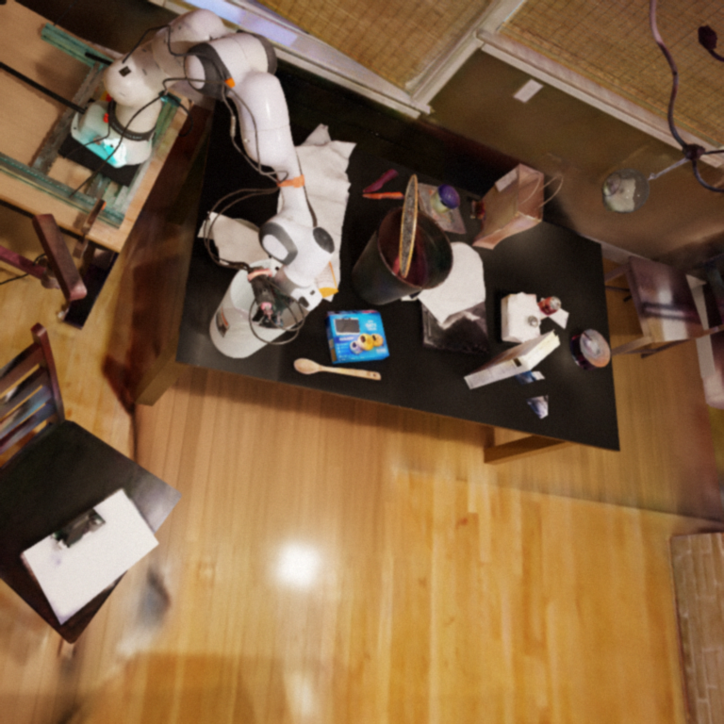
what is distance between the black chair located at <31, 508> and the flat black slab located at <479, 309>
[m] Number only. 1.60
Which has the larger distance to the camera, point <180, 571> or the black chair located at <31, 508>? point <180, 571>
Need depth of the brown paper bag located at <525, 189> from the camera. [m] Number only. 2.51
